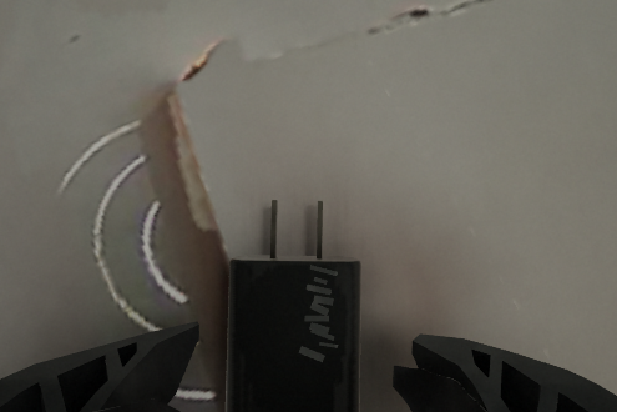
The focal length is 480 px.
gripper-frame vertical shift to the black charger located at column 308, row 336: 0.1 inches up
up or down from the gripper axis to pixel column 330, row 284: up
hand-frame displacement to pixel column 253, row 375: 0.5 inches to the left, 0.3 inches down and 0.2 inches forward
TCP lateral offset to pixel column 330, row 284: 0.3 inches to the right
